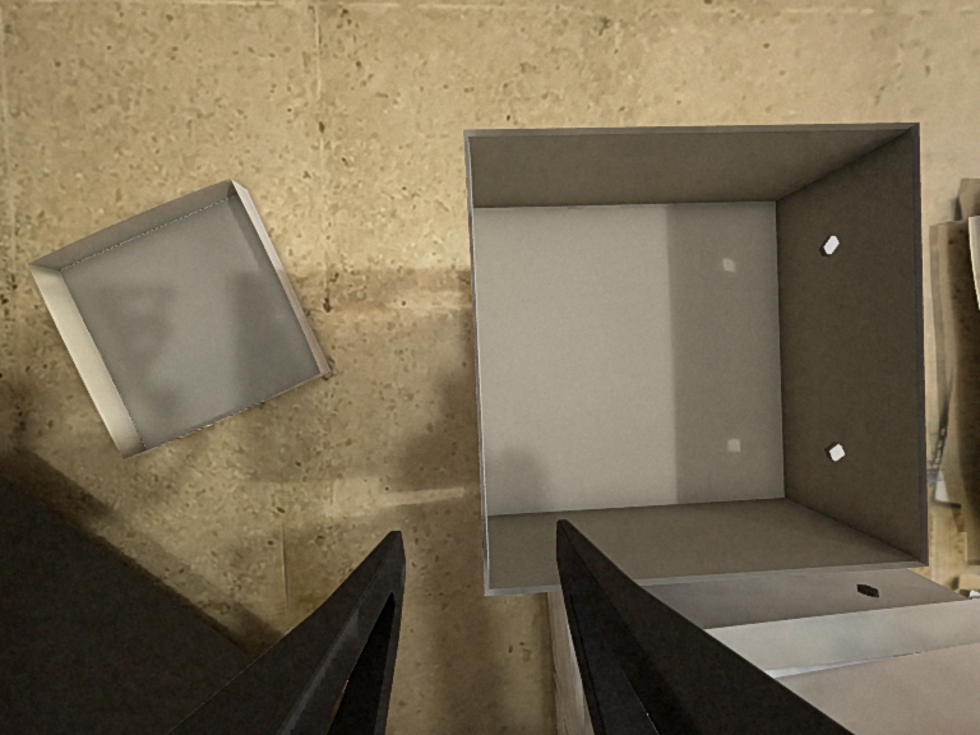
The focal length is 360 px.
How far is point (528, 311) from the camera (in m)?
0.223
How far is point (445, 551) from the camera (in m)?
0.380
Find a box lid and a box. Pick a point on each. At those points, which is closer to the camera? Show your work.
Box lid: at (245, 332), depth ≈ 36.5 cm
Box: at (605, 331), depth ≈ 22.5 cm
Depths: 22.5 < 36.5
Closer to the camera: box
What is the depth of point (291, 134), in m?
0.362
